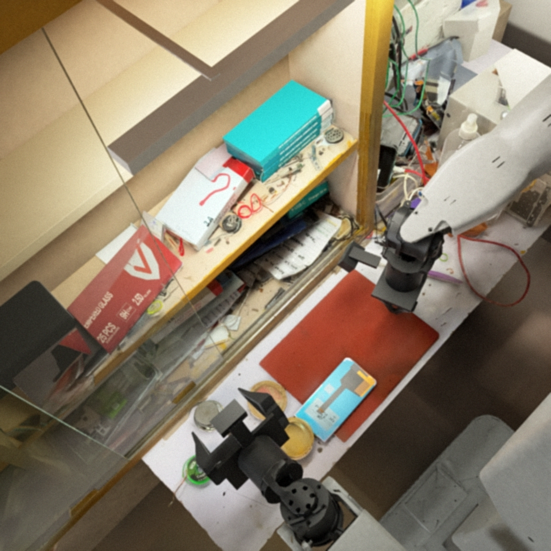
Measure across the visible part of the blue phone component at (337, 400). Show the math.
True size ≈ 6.7 cm
Edge pixels: (321, 385), (351, 412)
Size in the image = √((351 - 321)² + (412 - 385)²) = 40 px
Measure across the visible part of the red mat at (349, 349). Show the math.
True size ≈ 19.9 cm
Edge pixels: (309, 312), (393, 390)
Size in the image = √((393 - 309)² + (390 - 312)²) = 115 px
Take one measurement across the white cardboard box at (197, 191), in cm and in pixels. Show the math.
True size ≈ 8.5 cm
Edge pixels: (182, 180), (226, 212)
Size in the image = √((226 - 182)² + (212 - 180)²) = 54 px
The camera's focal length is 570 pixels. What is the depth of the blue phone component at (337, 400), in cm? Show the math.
Depth = focal length · true size / size in the image = 570 · 6.7 / 40 = 95.5 cm
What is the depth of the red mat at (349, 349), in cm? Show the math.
Depth = focal length · true size / size in the image = 570 · 19.9 / 115 = 98.6 cm
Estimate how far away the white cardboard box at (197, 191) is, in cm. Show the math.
Depth = focal length · true size / size in the image = 570 · 8.5 / 54 = 89.7 cm
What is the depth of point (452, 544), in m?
1.167
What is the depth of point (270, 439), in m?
0.773
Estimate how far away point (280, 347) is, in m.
1.000
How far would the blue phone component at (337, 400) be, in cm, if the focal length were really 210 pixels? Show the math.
Depth = focal length · true size / size in the image = 210 · 6.7 / 40 = 35.2 cm
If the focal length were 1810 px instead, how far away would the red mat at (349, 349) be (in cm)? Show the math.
Depth = focal length · true size / size in the image = 1810 · 19.9 / 115 = 313.2 cm
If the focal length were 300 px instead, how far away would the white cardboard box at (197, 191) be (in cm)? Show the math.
Depth = focal length · true size / size in the image = 300 · 8.5 / 54 = 47.2 cm
